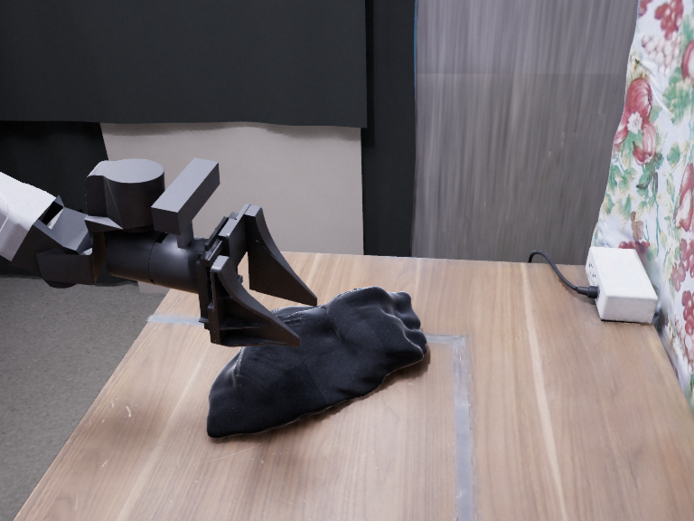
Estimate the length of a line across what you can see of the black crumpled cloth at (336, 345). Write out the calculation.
True span ≈ 29.6 cm
Opposite edges: (209, 392), (418, 316)
Apparent span = sqrt((418 - 209)^2 + (392 - 316)^2) = 222 px
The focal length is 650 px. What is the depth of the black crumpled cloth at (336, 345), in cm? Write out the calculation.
Distance = focal length * true span / apparent span = 650 * 29.6 / 222 = 86.7 cm
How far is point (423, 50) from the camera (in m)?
2.050
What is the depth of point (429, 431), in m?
0.760
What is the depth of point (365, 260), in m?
1.100
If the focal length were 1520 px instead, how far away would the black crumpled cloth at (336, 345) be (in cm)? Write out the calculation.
Distance = focal length * true span / apparent span = 1520 * 29.6 / 222 = 202.7 cm
